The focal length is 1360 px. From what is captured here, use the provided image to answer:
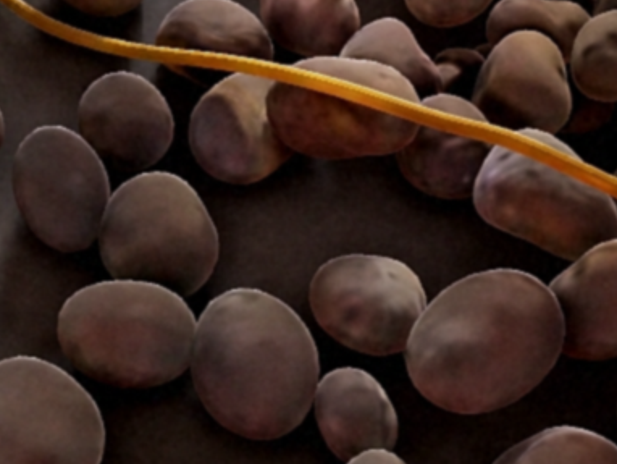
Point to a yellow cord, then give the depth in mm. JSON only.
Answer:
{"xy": [394, 109], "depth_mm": 436}

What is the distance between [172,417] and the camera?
1.481 feet

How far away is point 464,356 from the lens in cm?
39.8

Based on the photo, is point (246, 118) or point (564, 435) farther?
point (246, 118)

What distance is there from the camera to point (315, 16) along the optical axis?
521 millimetres

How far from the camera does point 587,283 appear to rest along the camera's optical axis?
0.420 meters

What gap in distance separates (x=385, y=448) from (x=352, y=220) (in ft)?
0.335

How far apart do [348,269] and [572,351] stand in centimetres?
7.7

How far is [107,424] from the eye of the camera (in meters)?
0.449

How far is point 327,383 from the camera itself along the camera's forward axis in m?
0.428

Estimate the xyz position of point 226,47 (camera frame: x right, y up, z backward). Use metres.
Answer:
(-0.030, 0.069, -0.508)

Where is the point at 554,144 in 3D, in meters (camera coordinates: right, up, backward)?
(0.082, 0.029, -0.448)

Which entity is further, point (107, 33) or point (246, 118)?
point (107, 33)

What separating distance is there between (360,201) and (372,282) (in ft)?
0.227

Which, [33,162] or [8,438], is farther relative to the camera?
[33,162]

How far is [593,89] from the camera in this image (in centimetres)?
47.9

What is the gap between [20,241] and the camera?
0.488 metres

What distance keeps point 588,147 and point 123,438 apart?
0.209 metres
